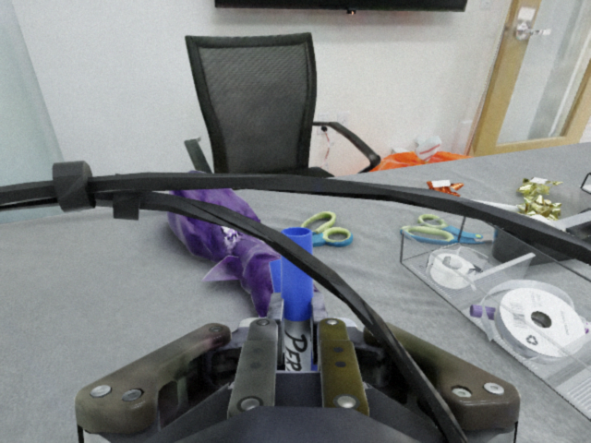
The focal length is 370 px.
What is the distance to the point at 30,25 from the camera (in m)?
1.412

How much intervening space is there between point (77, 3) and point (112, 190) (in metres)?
1.759

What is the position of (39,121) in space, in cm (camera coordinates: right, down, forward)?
(-108.1, -42.3, 157.7)

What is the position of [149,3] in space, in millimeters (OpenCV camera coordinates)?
(-588, -877, 1501)

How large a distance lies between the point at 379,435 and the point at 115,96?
1.847m

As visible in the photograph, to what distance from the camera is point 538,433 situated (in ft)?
1.075

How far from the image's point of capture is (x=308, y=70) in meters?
1.343

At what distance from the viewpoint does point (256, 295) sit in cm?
42.9

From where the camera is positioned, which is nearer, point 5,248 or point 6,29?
point 5,248

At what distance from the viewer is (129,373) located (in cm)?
11.9

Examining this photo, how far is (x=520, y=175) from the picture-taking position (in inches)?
31.63

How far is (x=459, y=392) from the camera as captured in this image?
10.9cm

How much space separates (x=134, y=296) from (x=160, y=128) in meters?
1.464

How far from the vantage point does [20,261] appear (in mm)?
515

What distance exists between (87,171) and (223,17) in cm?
177.8

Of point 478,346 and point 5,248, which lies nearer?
point 478,346

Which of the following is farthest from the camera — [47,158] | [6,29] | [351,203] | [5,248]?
[47,158]
